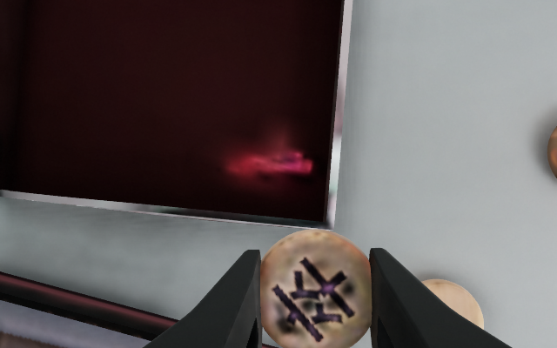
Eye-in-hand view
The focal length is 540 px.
When pixel 195,56 and pixel 327,305 are compared by distance to the camera, the closer is pixel 327,305.
Along the camera's viewing axis, pixel 66,144 is 18.3 cm out.
From the lens, pixel 21,325 is about 18.3 cm away.
Straight-line distance, pixel 327,305 to pixel 408,3: 11.2 cm.
Between pixel 244,329 and pixel 408,3, the object deeper in the scene is pixel 408,3.
The z-distance from the camera to pixel 397,335 is 8.6 cm.
